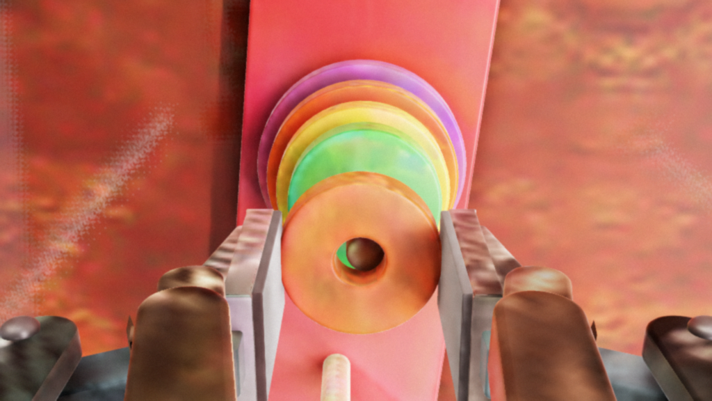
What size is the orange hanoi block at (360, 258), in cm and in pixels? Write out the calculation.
Real span: about 3.1 cm
Edges: (360, 171), (360, 333)
Span in the image = 333 - 171 = 162 px
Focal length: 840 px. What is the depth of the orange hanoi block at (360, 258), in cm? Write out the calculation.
Distance = focal length * real span / span in the image = 840 * 3.1 / 162 = 16.1 cm
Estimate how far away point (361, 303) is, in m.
0.157
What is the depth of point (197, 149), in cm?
22.6
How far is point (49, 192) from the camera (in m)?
0.230
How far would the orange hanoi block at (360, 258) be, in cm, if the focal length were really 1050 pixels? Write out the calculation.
Distance = focal length * real span / span in the image = 1050 * 3.1 / 162 = 20.1 cm
